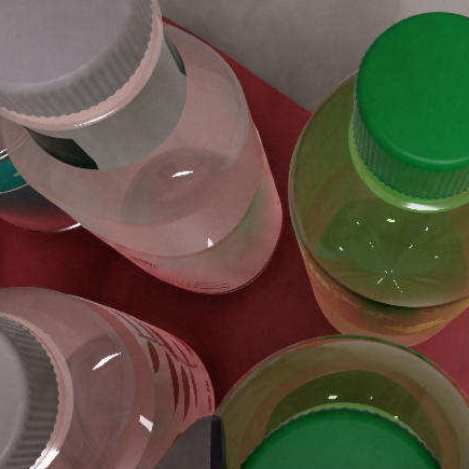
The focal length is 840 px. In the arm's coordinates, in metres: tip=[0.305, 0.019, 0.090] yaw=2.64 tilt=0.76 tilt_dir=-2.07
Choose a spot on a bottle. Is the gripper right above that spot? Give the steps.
Bottle: at (211, 203)
Where the gripper would land: (345, 423)
Offset right in the image ≈ -0.036 m
Offset up in the image ≈ 0.059 m
Image right, in the arm's axes = (cos(yaw), sin(yaw)) = (cos(2.64), sin(2.64)) = (-0.877, 0.481)
Image up, in the arm's axes = (-sin(yaw), cos(yaw)) = (-0.481, -0.877)
Move = offset right * image right + offset up * image up = -0.036 * (-0.877, 0.481) + 0.059 * (-0.481, -0.877) = (0.003, -0.069) m
New position = tip + move = (0.305, 0.019) + (0.003, -0.069) = (0.308, -0.050) m
Length of the move = sqrt(0.003^2 + (-0.069)^2) = 0.069 m
Lined up (within 0.02 m)? 0.069 >= 0.02, so no
